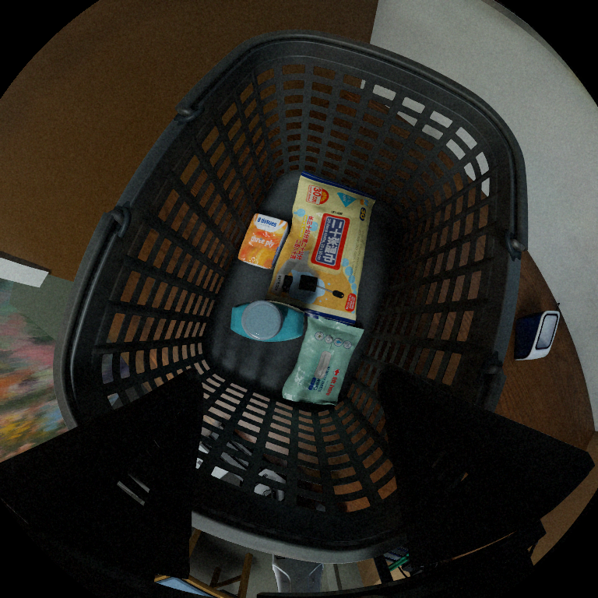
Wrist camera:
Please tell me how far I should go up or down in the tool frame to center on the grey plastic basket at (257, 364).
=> In the end effector's frame, the vertical correction needed to align with the grey plastic basket at (257, 364) is 0.176 m down.
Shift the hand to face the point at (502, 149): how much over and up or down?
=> To center the point at (502, 149) on the tool axis, the gripper moves 0.209 m right and 0.136 m up.
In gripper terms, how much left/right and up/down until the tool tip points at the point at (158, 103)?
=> Aiming the tool tip at the point at (158, 103) without moving forward requires 0.188 m left and 0.220 m up.
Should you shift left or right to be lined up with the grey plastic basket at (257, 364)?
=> With respect to the fingers, the grey plastic basket is located on the left.
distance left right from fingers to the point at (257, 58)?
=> The left-right offset of the point at (257, 58) with respect to the end effector is 0.033 m left.
